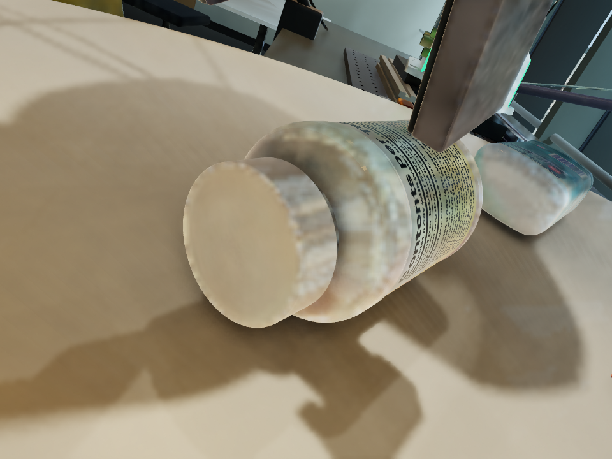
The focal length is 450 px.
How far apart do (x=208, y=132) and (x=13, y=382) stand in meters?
0.151

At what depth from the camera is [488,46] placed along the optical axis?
0.060m

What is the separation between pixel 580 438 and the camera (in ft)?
0.443

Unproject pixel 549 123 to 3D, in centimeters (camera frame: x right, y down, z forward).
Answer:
(98.3, -42.6, 176.8)

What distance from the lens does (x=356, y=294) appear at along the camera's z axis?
0.364 ft

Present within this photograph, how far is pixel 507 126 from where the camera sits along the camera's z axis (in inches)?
27.32

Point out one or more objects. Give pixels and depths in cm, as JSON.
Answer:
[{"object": "blue container", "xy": [539, 190], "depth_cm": 24.2}]

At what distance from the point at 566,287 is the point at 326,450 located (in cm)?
17.8

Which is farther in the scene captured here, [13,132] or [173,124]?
[173,124]

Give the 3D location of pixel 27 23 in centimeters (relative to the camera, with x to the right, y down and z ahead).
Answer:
(-15.1, -11.2, 25.1)

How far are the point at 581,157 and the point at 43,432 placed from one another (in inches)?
71.74

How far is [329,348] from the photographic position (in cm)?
12.9

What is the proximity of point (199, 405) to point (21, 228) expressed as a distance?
0.071 metres

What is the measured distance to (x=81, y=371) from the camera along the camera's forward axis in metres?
0.097

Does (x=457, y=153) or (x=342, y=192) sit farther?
(x=457, y=153)

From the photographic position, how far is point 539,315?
189 mm

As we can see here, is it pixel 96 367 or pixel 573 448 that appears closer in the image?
pixel 96 367

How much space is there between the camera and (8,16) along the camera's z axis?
25.0 cm
